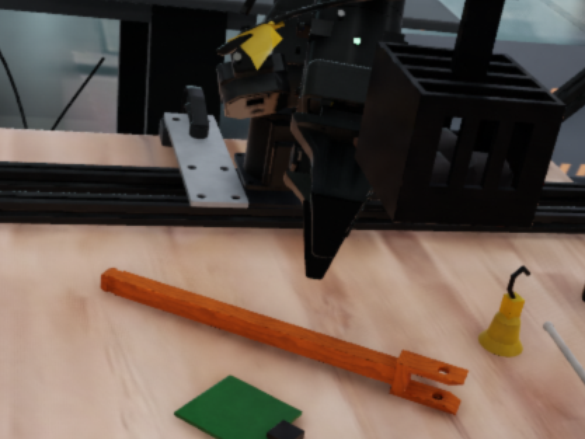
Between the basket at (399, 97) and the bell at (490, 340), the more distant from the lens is the bell.
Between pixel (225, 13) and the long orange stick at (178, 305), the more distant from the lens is pixel (225, 13).
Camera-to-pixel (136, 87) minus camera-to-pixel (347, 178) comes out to 58.2 inches.
